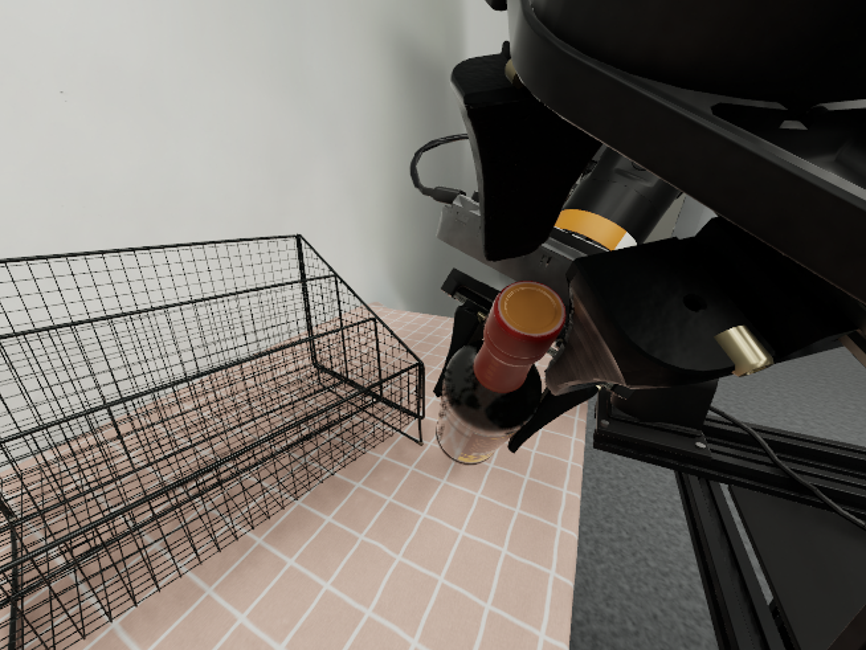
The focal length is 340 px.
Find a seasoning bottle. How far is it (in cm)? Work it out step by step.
Location: (495, 413)
Endpoints: (442, 388), (522, 426)
Size in the image = sqrt((522 - 442)^2 + (426 - 388)^2) = 89 px
Actual size ≈ 5.2 cm
Depth = focal length * actual size / size in the image = 340 * 5.2 / 89 = 19.9 cm
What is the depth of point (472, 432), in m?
0.22
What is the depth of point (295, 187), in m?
0.68
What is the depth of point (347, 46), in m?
0.73
